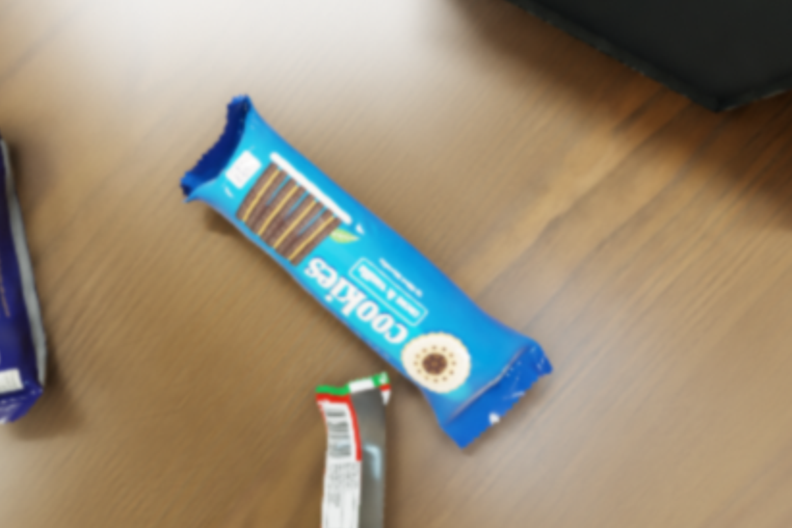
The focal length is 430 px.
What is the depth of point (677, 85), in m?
0.213
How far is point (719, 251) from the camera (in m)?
0.220
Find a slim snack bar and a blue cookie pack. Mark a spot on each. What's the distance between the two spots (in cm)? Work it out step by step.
Slim snack bar: pixel (347, 415), depth ≈ 19.9 cm
Blue cookie pack: pixel (338, 249), depth ≈ 17.8 cm
Offset across the image ≈ 7.6 cm
Depth offset = 19.9 - 17.8 = 2.1 cm
Total distance = sqrt(offset across the image^2 + depth offset^2) = sqrt(7.6^2 + 2.1^2) = 7.9 cm
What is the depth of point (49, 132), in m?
0.214
